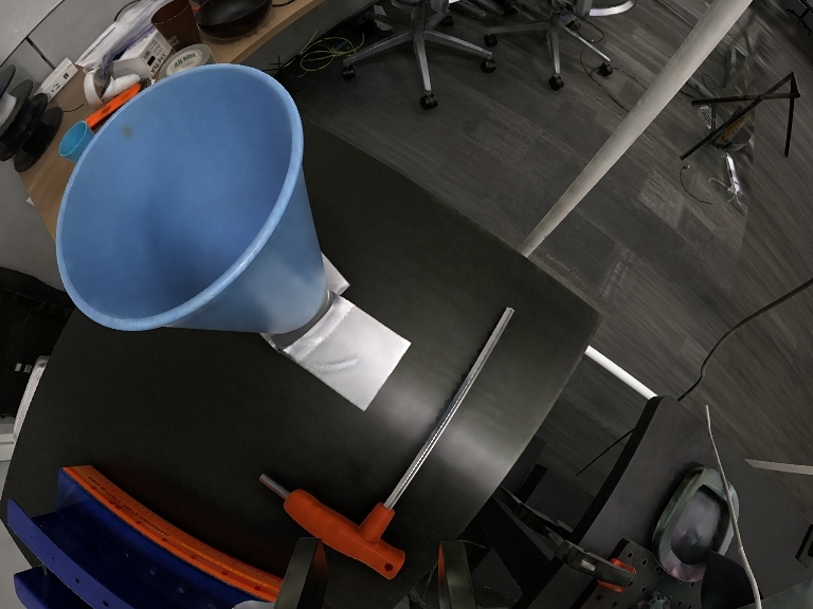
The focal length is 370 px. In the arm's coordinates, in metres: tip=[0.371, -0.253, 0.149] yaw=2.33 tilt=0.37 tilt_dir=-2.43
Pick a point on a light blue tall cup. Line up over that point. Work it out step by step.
Light blue tall cup: at (214, 196)
Spot straight below the gripper: (390, 480)
Error right in the picture: about -0.084 m
Error up in the picture: about 0.141 m
Picture right, in the arm's axes = (cos(yaw), sin(yaw)) = (cos(2.33), sin(2.33)) = (-0.688, 0.725)
Picture up, in the arm's axes = (-sin(yaw), cos(yaw)) = (-0.725, -0.688)
Move = error right * picture right + error up * picture up = -0.084 * (-0.688, 0.725) + 0.141 * (-0.725, -0.688) = (-0.044, -0.158) m
Goal = tip + move = (0.371, -0.253) + (-0.044, -0.158) = (0.327, -0.411) m
Distance to move = sqrt((-0.044)^2 + (-0.158)^2) = 0.164 m
Lined up before moving (within 0.02 m)? 0.164 >= 0.02, so no
